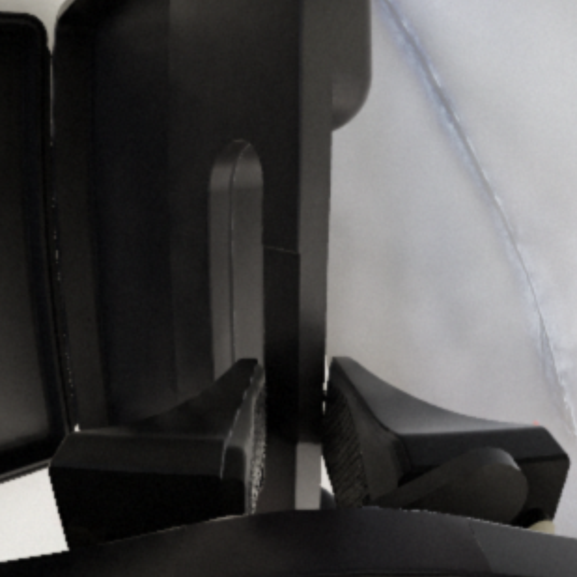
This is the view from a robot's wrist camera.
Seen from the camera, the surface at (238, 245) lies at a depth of 5.8 in.
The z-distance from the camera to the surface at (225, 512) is 2.1 in.
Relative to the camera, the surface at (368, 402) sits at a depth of 3.3 in.
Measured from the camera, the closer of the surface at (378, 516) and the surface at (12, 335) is the surface at (378, 516).
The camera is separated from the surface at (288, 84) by 4.1 in.
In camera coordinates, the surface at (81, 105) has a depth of 10.4 in.
